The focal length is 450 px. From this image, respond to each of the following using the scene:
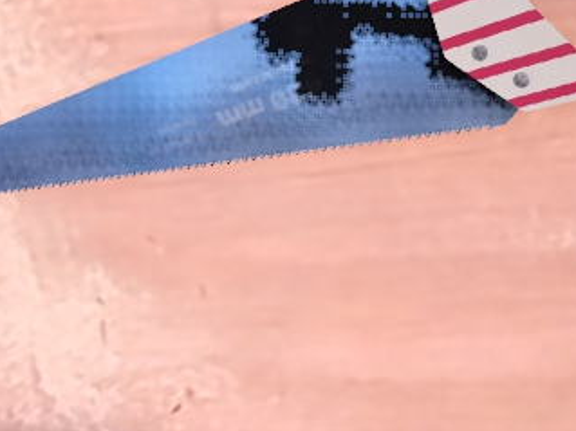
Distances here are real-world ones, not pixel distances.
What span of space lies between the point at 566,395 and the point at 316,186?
224mm

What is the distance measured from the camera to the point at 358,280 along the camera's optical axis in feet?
1.07

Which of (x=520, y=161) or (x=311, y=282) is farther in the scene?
(x=311, y=282)

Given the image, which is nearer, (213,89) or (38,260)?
(213,89)

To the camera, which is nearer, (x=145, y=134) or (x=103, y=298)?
(x=145, y=134)

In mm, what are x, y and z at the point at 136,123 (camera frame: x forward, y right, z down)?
(324, -98, -68)

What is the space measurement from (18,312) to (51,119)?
0.583ft

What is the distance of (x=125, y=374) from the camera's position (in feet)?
1.40

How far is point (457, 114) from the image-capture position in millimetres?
249

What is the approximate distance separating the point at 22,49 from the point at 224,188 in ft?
0.57

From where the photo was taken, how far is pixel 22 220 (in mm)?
401

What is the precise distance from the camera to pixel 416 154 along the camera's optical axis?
27.7 centimetres

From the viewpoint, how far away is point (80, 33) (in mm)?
322

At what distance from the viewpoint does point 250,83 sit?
0.937 feet

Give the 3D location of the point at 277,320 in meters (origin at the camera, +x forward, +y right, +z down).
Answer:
(0.360, -0.001, 0.071)

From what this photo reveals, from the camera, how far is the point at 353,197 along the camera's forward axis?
0.30 metres

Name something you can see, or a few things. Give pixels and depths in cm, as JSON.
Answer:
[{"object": "hand saw", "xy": [372, 62], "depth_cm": 25.4}]

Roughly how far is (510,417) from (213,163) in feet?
0.90
